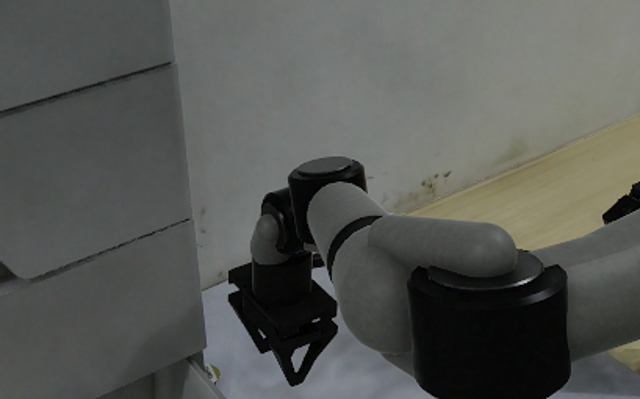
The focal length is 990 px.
Prompt: What distance separates the point at (x=346, y=86) from the camera in centimetres?
Response: 133 cm

Prompt: Depth reading at the point at (x=360, y=193) in centimetres?
Response: 74 cm

Prompt: is the point at (x=429, y=32) further away than 220 cm from cam
Response: no

Prompt: Give the range difference of the point at (x=352, y=155) relative to the point at (x=75, y=149). I need it in centimetres.
Response: 61 cm

Prompt: Let me know the depth of the point at (x=496, y=99). I need it in centimetres.
Response: 153 cm

Prompt: Let me know the depth of the point at (x=111, y=290). I need it in centimetres.
Response: 87 cm

Prompt: The point at (x=111, y=290) and the point at (x=75, y=149): distance in centimetres?
Response: 15 cm

